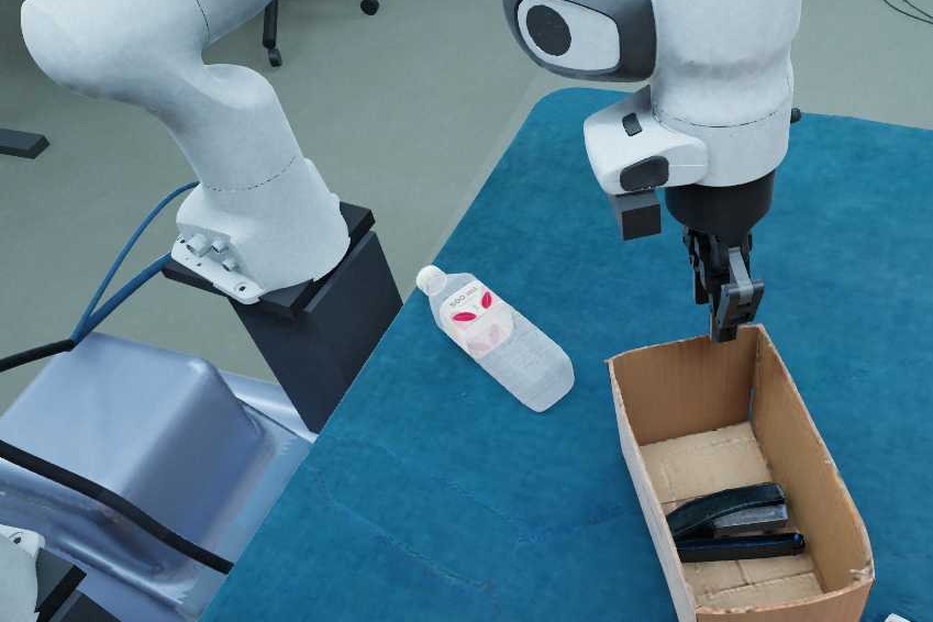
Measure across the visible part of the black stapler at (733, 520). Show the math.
Real size ≈ 5.9 cm
Edge pixels: (729, 489), (739, 560)
Size in the image = √((739 − 729)² + (560 − 489)²) = 72 px
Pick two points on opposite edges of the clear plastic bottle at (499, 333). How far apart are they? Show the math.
Real size ≈ 7.0 cm
Edge pixels: (475, 361), (519, 312)
Size in the image = √((519 − 475)² + (361 − 312)²) = 66 px
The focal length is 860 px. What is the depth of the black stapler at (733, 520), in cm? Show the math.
Distance = focal length × real size ÷ size in the image = 860 × 5.9 ÷ 72 = 70.5 cm
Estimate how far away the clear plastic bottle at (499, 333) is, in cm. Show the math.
Distance = focal length × real size ÷ size in the image = 860 × 7.0 ÷ 66 = 91.2 cm
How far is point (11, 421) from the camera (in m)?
0.893
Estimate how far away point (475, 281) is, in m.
0.909
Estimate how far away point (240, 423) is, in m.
0.985
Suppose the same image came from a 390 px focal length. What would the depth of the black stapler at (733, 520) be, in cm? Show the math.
Distance = focal length × real size ÷ size in the image = 390 × 5.9 ÷ 72 = 32.0 cm
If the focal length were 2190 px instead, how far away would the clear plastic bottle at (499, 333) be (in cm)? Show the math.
Distance = focal length × real size ÷ size in the image = 2190 × 7.0 ÷ 66 = 232.3 cm
